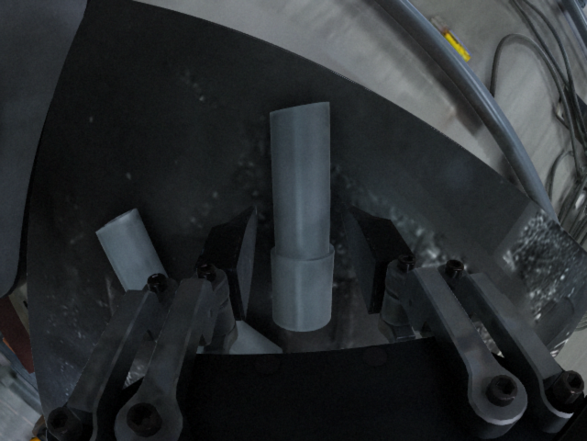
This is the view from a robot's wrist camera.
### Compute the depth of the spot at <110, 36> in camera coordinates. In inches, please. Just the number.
4.8

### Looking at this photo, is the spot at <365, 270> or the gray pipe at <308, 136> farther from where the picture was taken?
gray pipe at <308, 136>

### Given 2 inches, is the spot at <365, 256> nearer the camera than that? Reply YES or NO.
NO.

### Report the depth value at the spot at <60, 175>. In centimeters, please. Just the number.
14.3

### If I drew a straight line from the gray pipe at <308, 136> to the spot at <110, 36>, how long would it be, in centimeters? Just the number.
12.3

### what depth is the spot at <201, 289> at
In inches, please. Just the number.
2.4

